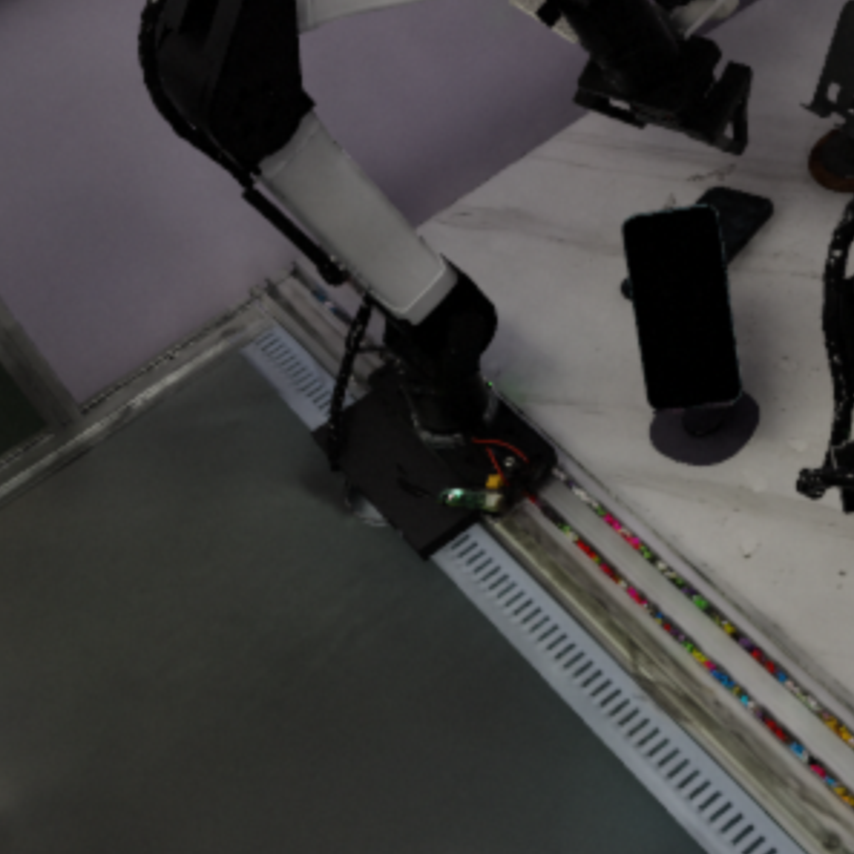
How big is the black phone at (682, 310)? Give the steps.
True size ≈ 14.6 cm
Opposite edges: (668, 210), (696, 408)
Apparent size = √((696 − 668)² + (408 − 210)²) = 200 px
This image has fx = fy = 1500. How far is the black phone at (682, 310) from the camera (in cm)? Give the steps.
Depth = focal length × true size ÷ apparent size = 1500 × 14.6 ÷ 200 = 109.5 cm
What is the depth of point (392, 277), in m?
1.072
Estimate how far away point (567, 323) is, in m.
1.285
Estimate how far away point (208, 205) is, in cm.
134.4
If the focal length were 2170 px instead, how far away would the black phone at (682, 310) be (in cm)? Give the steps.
Depth = focal length × true size ÷ apparent size = 2170 × 14.6 ÷ 200 = 158.4 cm
